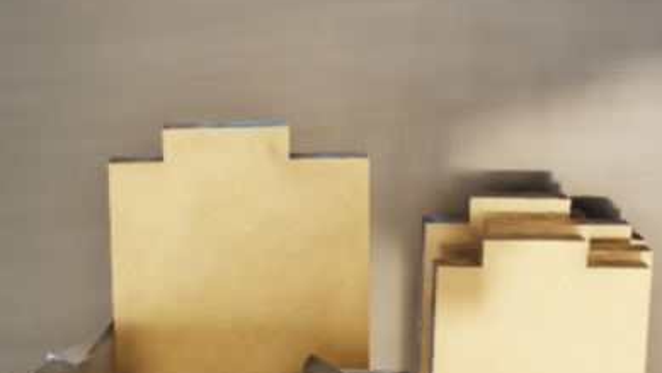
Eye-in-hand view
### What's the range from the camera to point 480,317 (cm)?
About 14.3 centimetres

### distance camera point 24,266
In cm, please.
About 15.1 centimetres

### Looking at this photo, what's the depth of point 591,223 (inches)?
About 5.9 inches

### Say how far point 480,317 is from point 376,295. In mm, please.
About 16 millimetres

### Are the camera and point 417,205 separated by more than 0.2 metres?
No

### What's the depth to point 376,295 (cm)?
About 15.5 centimetres

